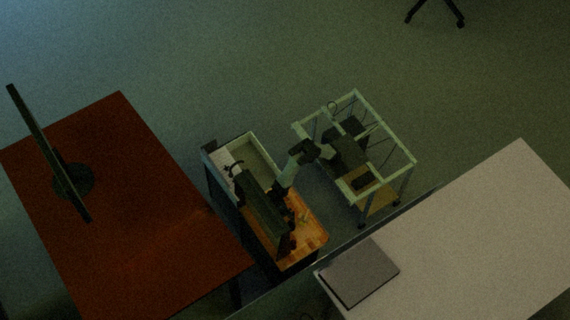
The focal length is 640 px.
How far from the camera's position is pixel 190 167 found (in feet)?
12.823

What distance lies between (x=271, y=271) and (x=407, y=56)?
1.852 meters

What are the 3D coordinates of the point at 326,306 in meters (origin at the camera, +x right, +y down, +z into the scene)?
(0.211, 0.751, 3.270)

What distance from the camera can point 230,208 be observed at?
3.451 m

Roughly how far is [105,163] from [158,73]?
1.247 meters

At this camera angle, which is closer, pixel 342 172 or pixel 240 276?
pixel 342 172

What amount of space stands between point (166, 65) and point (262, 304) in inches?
74.49

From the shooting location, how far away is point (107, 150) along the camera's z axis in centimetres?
314.6

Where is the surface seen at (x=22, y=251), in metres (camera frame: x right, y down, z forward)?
(-1.495, 0.522, 3.639)

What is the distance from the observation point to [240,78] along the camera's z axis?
165.88 inches

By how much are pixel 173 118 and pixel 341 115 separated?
107.1 cm

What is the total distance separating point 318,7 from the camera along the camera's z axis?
14.762 feet

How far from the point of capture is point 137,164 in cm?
311.5

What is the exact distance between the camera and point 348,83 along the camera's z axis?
421.7cm

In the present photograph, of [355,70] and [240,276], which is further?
[355,70]

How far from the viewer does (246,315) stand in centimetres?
306.0

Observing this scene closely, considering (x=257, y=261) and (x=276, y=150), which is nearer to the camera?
(x=257, y=261)
